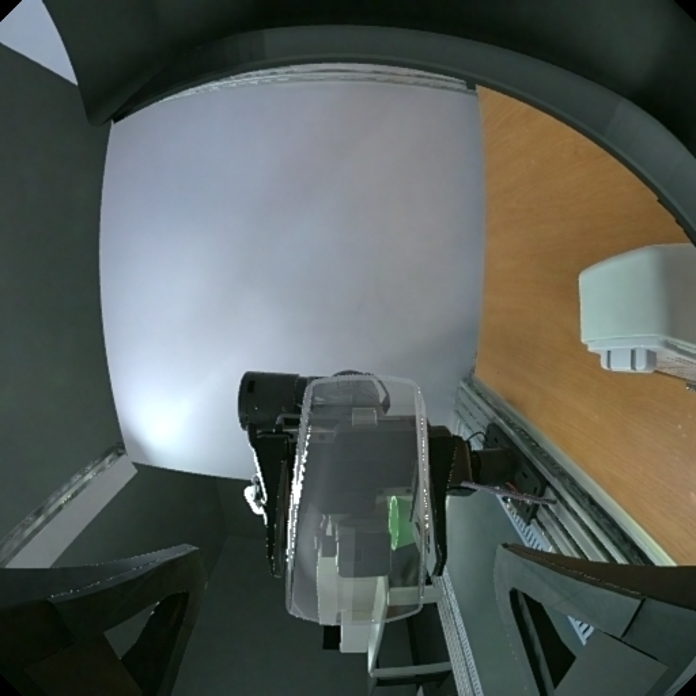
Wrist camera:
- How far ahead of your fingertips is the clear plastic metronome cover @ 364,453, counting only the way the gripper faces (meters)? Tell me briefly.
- The clear plastic metronome cover @ 364,453: 0.021 m.
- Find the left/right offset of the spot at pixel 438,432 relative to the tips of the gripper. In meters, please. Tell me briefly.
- Roughly 0.053 m right.
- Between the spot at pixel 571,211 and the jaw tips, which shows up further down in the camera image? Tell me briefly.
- In the camera image, the jaw tips appear further down.
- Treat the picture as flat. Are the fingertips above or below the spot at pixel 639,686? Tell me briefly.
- The fingertips appear above the spot at pixel 639,686 in the picture.
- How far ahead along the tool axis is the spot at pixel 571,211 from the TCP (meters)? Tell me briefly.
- 0.248 m more.
